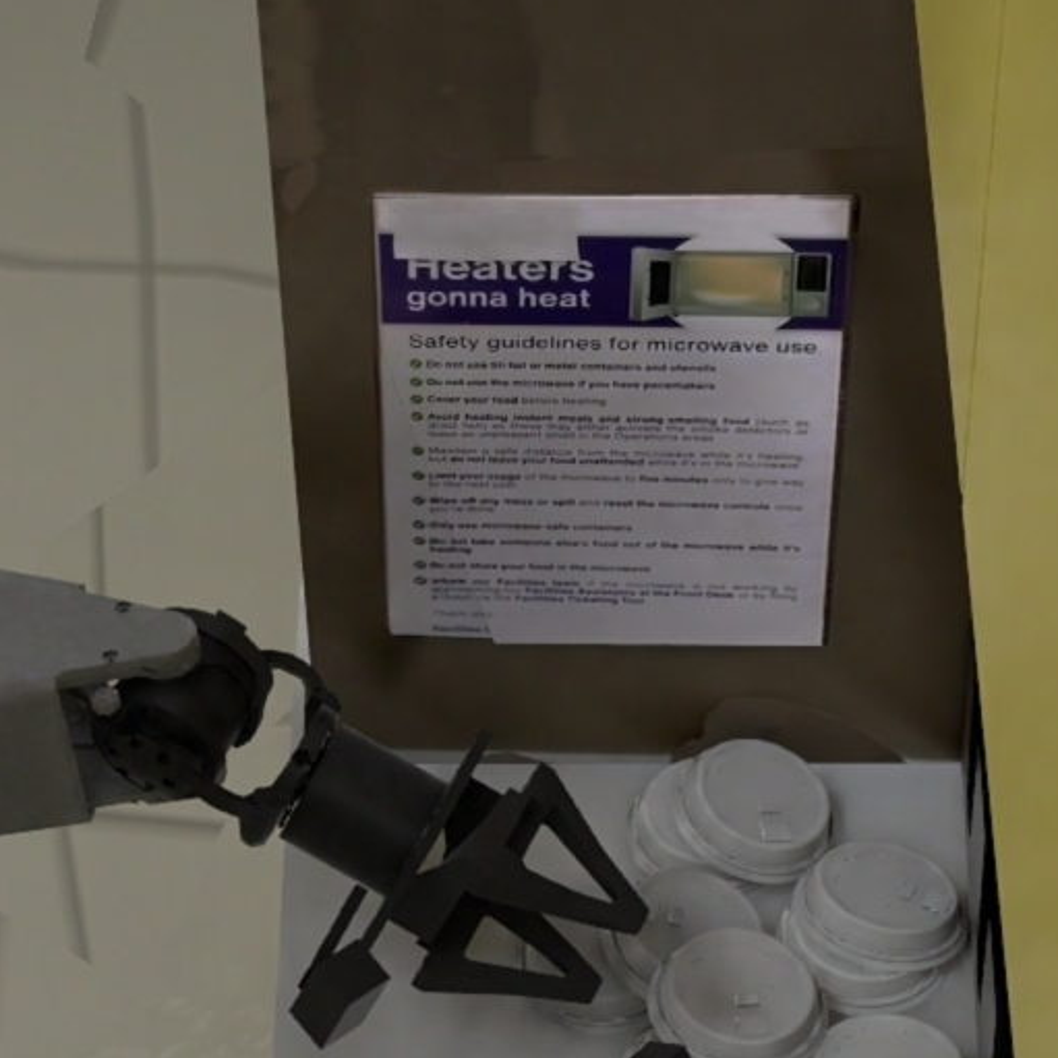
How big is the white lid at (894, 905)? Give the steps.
Physical size: about 8.0 cm
Edges: (793, 905), (962, 905)
Apparent size = 962 - 793 = 169 px
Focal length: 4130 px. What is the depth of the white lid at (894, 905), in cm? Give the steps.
Distance from the camera = focal length * physical size / apparent size = 4130 * 8.0 / 169 = 195.5 cm
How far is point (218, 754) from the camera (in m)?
1.779
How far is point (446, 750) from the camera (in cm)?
207.9
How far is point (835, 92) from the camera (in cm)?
174.5
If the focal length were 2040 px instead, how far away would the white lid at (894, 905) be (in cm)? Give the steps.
Distance from the camera = focal length * physical size / apparent size = 2040 * 8.0 / 169 = 96.6 cm
